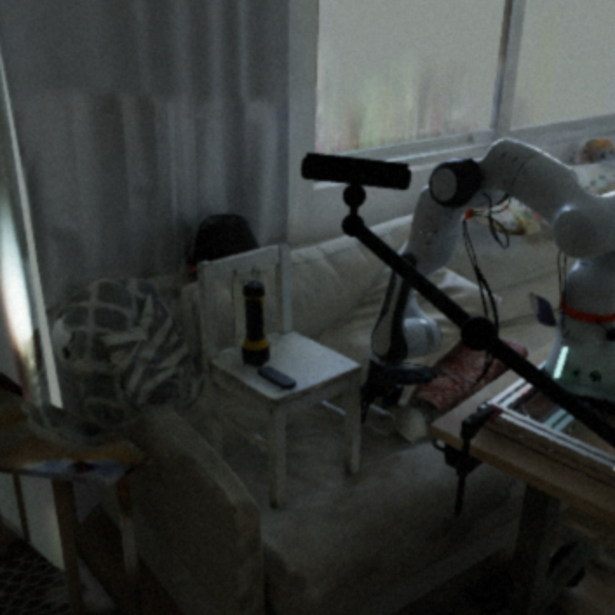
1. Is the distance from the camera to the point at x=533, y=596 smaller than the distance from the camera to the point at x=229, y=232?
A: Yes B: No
A
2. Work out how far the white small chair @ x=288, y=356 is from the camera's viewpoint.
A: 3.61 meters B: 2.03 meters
B
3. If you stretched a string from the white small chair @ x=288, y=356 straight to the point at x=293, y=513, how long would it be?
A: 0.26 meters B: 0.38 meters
B
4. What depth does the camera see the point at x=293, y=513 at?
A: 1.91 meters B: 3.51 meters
A
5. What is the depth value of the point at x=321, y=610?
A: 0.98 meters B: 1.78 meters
B
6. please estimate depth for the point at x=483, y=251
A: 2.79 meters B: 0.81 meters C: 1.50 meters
A
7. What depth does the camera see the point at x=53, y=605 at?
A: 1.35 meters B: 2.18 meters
B
